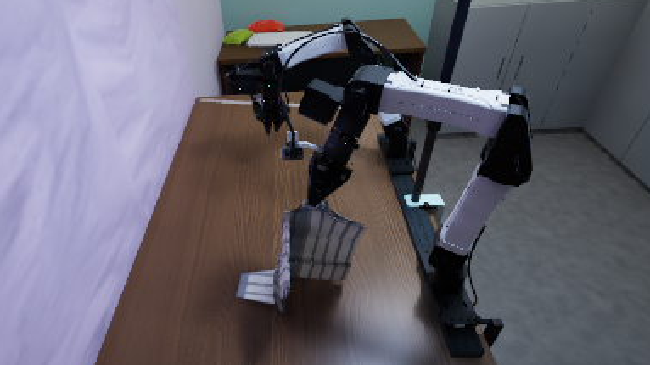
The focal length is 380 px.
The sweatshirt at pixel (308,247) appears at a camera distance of 0.83 meters.
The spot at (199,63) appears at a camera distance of 1.81 meters.
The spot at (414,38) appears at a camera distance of 2.33 meters.
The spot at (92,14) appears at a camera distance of 0.78 meters.
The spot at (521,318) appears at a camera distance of 1.73 meters.
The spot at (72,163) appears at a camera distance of 0.69 meters.
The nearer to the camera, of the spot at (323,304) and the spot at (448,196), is the spot at (323,304).
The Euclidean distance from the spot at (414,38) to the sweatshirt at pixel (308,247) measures 1.87 meters.
